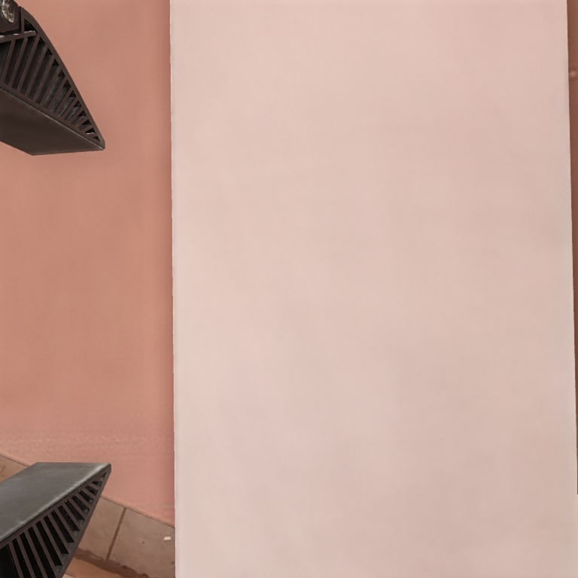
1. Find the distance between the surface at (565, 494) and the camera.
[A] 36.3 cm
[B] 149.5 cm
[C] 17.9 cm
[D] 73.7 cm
[C]
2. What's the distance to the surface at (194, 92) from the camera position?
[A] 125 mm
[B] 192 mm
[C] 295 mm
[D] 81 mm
[B]
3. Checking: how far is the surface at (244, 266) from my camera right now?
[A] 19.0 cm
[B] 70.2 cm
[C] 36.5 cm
[A]
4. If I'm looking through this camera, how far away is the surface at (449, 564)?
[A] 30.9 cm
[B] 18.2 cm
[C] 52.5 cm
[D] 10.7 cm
[B]
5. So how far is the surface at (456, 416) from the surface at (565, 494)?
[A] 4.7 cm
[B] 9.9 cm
[A]
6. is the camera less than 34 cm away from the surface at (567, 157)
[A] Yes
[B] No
[A]
